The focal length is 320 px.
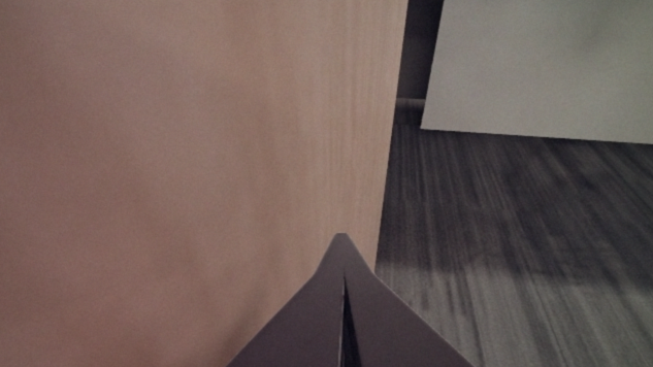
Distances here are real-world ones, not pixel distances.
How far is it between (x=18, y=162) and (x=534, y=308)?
2.803 feet

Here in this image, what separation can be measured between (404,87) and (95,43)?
1567mm

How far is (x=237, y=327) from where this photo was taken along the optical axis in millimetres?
107

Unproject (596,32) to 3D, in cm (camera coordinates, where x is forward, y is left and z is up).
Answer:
(100.1, -83.2, 46.5)

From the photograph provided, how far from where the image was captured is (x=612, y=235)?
2.800 ft

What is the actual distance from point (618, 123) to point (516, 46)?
1.586ft

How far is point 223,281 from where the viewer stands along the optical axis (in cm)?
9.2

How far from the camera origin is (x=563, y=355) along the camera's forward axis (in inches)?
24.19

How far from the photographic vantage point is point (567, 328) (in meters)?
0.656

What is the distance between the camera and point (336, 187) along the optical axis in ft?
0.652

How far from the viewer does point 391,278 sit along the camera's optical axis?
75.5 cm

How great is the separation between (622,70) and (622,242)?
0.595m

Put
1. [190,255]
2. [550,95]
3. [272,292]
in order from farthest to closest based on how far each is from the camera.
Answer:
[550,95], [272,292], [190,255]

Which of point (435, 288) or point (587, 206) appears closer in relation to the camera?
point (435, 288)

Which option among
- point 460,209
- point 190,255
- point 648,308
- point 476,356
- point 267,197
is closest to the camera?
point 190,255

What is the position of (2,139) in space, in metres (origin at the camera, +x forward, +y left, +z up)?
(0.038, 0.038, 0.005)

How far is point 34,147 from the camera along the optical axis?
0.135 feet

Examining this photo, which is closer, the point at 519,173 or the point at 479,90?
the point at 519,173

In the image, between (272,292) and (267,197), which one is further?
(272,292)

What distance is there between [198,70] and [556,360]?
79.3 centimetres

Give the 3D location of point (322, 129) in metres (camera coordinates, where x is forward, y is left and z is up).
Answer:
(0.150, 0.002, 0.025)

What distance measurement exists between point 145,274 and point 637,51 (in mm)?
1446

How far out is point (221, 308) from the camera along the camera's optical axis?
94 mm
